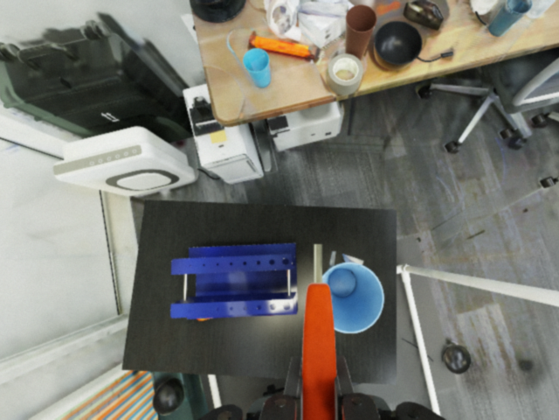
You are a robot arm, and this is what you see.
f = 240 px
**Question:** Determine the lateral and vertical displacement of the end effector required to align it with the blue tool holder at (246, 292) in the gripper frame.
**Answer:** left 5.2 inches, down 1.0 inches

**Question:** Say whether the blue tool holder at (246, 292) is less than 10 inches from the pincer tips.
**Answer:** no

